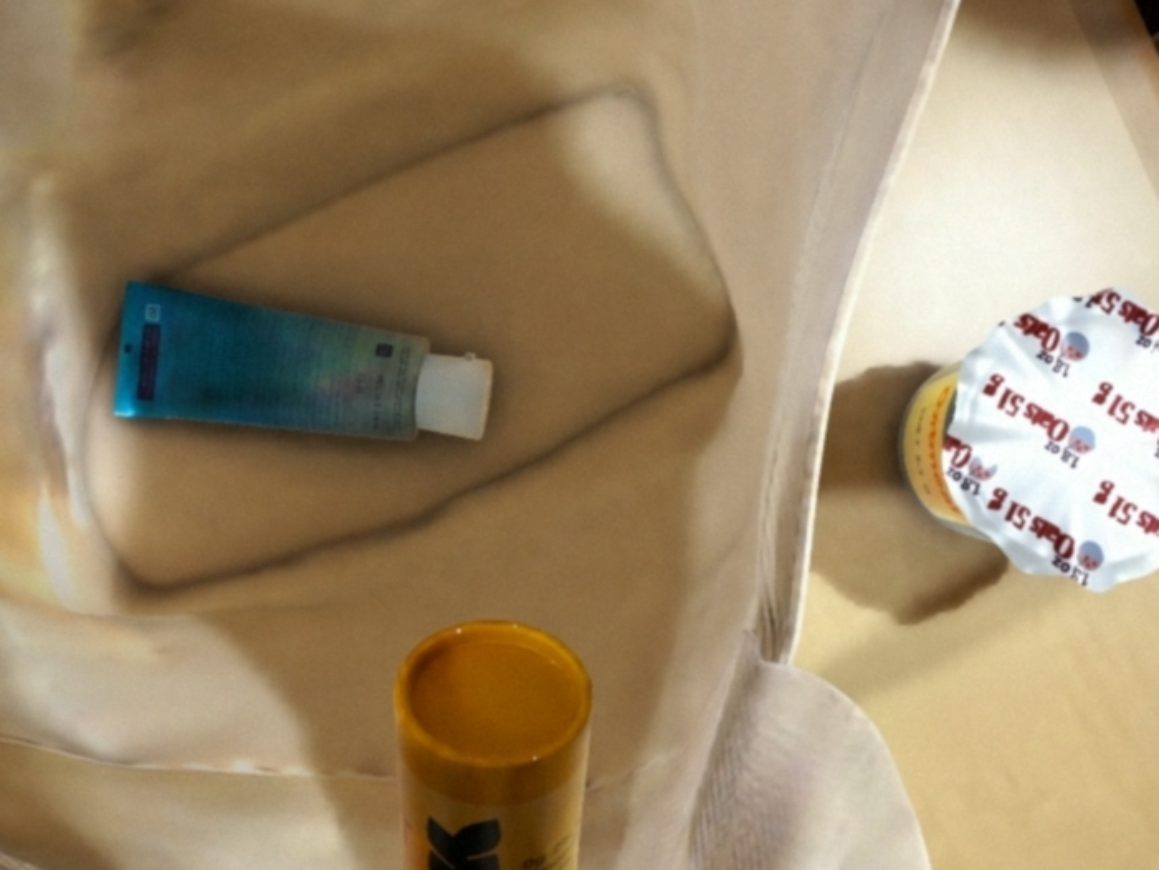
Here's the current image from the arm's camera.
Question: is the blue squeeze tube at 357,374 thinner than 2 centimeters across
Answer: No

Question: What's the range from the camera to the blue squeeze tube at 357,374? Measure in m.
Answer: ~0.478 meters

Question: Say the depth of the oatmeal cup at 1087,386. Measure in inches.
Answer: ~16.7 inches

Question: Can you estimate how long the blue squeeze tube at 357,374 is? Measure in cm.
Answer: ~12.2 centimeters

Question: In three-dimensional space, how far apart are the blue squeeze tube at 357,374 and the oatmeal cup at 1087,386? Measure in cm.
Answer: ~25.7 centimeters

